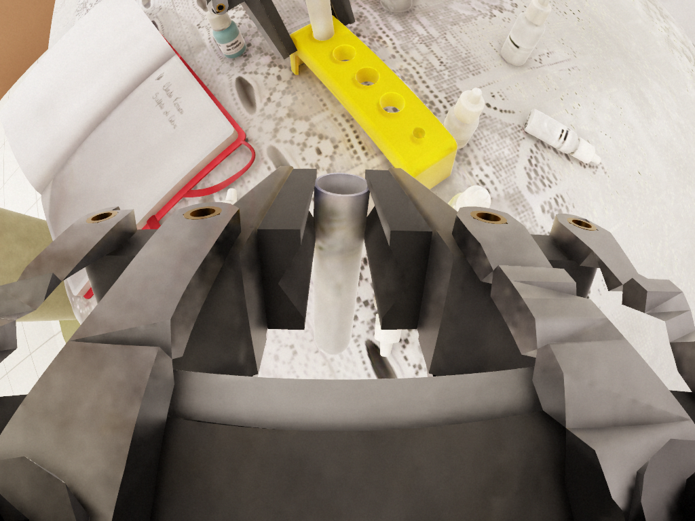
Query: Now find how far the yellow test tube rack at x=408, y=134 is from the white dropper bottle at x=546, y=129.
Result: 5.0 in
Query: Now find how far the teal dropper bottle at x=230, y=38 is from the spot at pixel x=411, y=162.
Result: 7.9 in
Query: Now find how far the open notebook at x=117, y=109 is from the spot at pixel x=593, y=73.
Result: 19.3 in
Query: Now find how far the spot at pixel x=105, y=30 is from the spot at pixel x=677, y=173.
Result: 24.9 in
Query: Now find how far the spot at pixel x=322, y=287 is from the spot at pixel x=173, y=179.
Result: 7.8 in
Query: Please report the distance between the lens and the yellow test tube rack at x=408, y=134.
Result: 7.8 in
